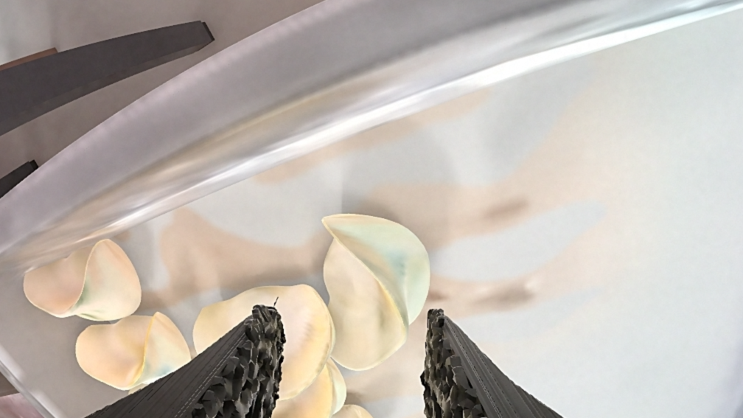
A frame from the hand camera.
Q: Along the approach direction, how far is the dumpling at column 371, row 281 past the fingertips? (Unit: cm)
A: ~2.0 cm
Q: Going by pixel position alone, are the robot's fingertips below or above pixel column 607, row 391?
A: above
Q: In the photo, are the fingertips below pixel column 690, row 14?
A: yes
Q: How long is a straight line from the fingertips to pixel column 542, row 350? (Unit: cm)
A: ~9.3 cm
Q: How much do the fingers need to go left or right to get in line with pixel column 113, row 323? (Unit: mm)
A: left: 107 mm
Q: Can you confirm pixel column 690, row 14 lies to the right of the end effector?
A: yes
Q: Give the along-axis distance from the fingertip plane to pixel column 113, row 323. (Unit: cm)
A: ~4.1 cm
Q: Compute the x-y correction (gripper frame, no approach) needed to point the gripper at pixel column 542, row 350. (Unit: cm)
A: right: 7.1 cm; down: 4.8 cm
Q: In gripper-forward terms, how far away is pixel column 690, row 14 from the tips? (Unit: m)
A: ~0.023 m
